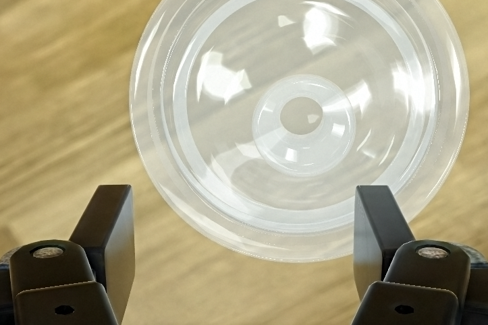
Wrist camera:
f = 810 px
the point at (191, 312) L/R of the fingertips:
Left
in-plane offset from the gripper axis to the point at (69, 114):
5.1 centimetres to the left; 1.0 centimetres up
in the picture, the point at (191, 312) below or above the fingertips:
Below
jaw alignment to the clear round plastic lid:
0.2 centimetres to the right; 2.1 centimetres up
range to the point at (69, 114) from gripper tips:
8.0 centimetres
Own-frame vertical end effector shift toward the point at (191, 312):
Down
